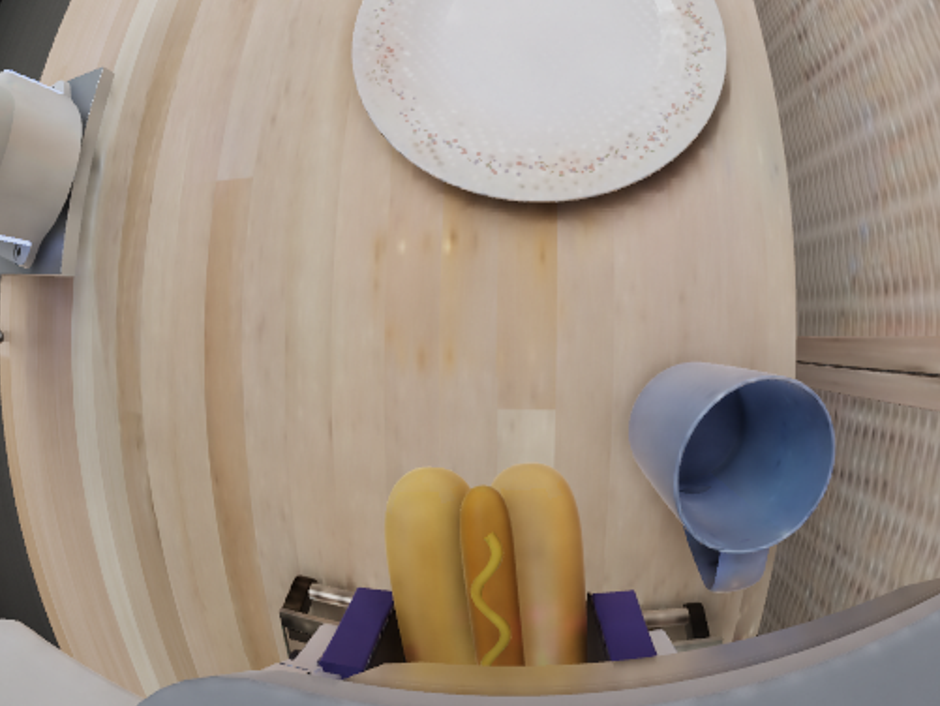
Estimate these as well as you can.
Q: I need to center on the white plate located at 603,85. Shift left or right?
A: right
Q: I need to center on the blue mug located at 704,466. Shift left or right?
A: right
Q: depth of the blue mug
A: approximately 267 millimeters
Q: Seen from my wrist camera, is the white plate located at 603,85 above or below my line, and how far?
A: up: 231 millimeters
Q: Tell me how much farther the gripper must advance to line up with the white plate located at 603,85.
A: approximately 174 millimeters
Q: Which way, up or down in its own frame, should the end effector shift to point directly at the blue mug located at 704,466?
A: down
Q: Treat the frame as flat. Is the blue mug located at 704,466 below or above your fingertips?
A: above
